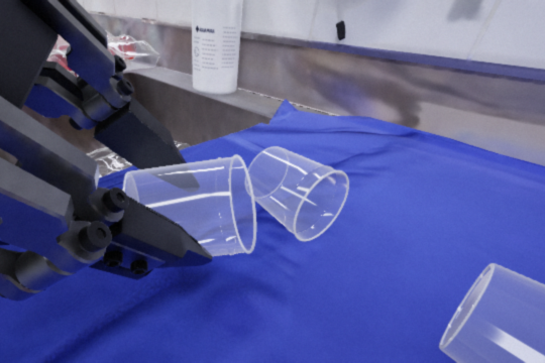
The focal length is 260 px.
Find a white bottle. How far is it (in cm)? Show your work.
Location: (216, 46)
Opposite edges: (191, 47), (239, 47)
Size in the image = 239 - 191 = 48 px
Real size ~ 8.4 cm
Depth = focal length * real size / size in the image = 260 * 8.4 / 48 = 45.5 cm
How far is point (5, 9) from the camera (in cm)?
6.8
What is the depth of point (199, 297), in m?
0.132
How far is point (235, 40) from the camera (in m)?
0.454
